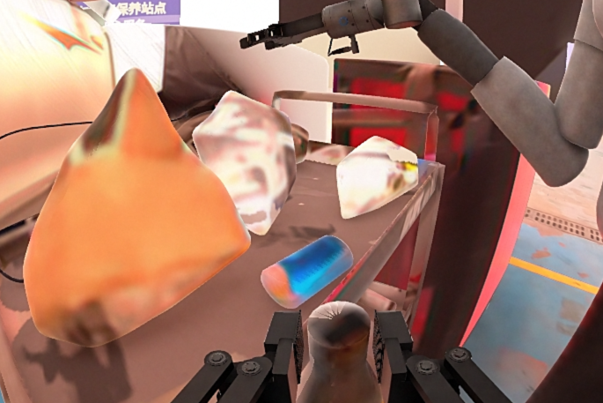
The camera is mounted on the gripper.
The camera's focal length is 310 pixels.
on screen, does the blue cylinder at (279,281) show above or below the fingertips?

Above.

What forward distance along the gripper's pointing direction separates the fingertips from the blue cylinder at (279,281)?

134 mm.

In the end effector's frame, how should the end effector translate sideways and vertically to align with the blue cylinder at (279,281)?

44 mm to the left, then 59 mm down.

